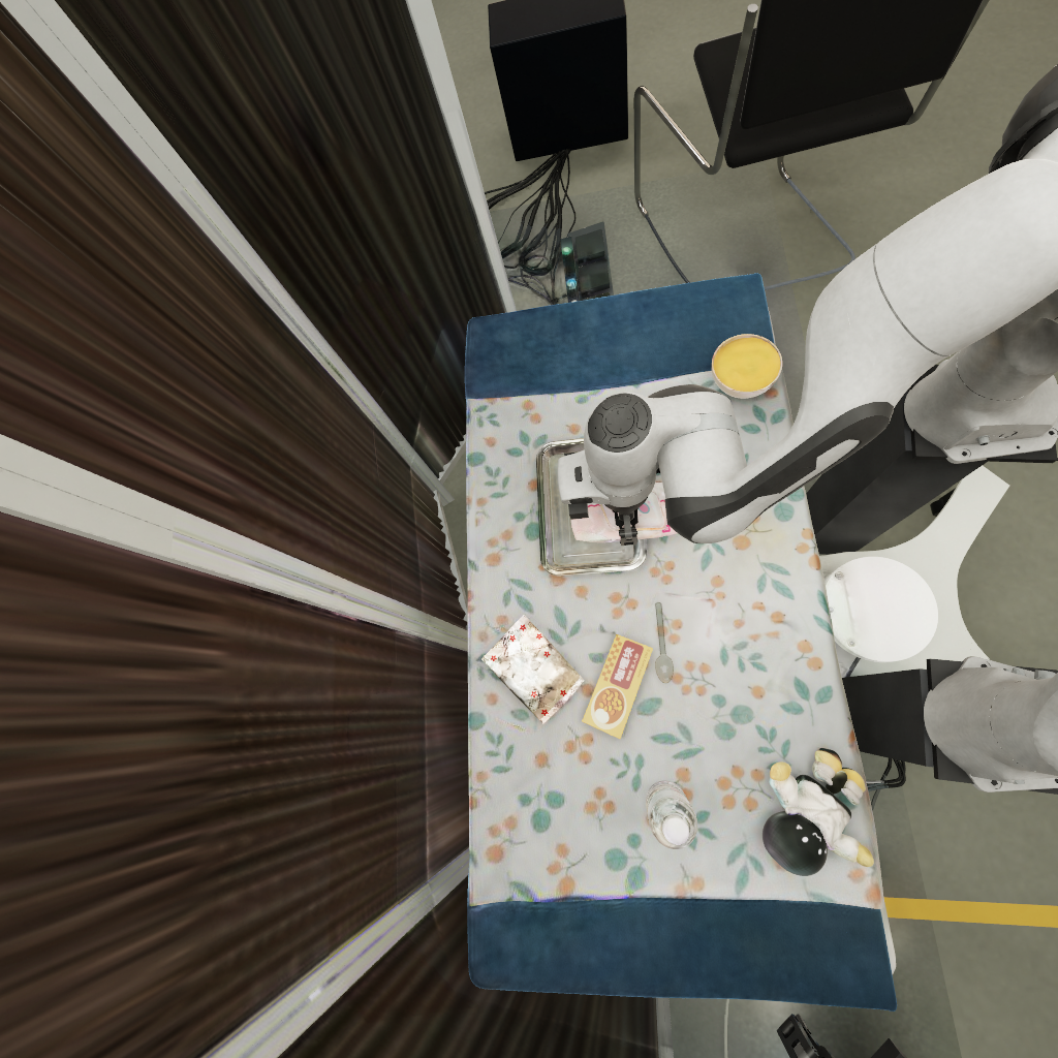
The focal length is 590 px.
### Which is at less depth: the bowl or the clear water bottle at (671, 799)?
clear water bottle

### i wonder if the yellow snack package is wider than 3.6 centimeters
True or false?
true

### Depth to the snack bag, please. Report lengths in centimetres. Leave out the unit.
95.4

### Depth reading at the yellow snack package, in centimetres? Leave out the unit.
93.6

